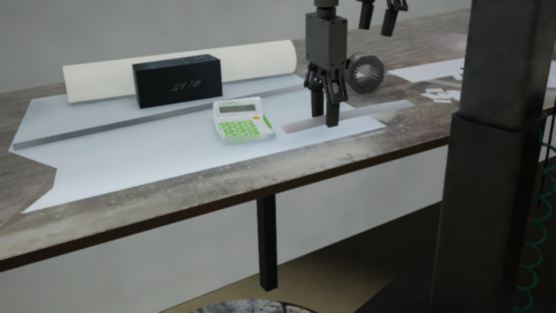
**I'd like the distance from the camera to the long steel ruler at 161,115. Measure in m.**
about 1.35m

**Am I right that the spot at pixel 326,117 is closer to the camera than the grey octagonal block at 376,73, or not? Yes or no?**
yes

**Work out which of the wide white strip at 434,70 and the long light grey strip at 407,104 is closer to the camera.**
the long light grey strip

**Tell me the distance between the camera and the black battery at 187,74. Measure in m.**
about 1.41m

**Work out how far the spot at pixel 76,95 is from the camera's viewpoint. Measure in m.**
about 1.41m

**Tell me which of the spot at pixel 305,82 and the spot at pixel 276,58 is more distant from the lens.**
the spot at pixel 276,58

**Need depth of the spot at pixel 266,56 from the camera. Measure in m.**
about 1.55m

